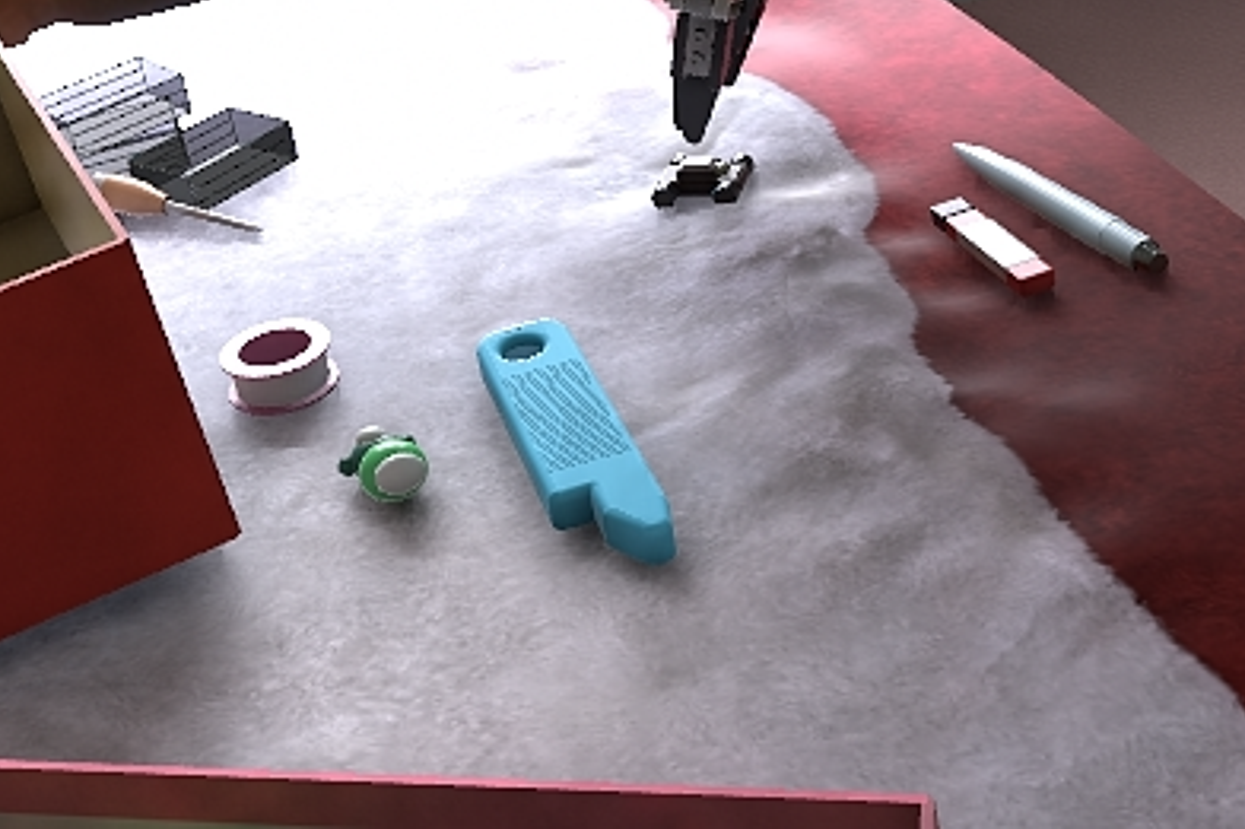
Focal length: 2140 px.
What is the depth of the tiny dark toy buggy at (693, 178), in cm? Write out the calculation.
True size ≈ 3.9 cm
Edges: (658, 182), (752, 173)
Size in pixels = sqrt((752 - 658)^2 + (182 - 173)^2) = 94 px
Distance = focal length * true size / size in pixels = 2140 * 3.9 / 94 = 88.8 cm
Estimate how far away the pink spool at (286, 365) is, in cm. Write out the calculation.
True size ≈ 3.6 cm
Edges: (232, 379), (326, 355)
Size in pixels = sqrt((326 - 232)^2 + (379 - 355)^2) = 97 px
Distance = focal length * true size / size in pixels = 2140 * 3.6 / 97 = 79.4 cm
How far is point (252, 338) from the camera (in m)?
0.808
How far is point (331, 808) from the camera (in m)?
0.474
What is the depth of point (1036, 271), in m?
0.760
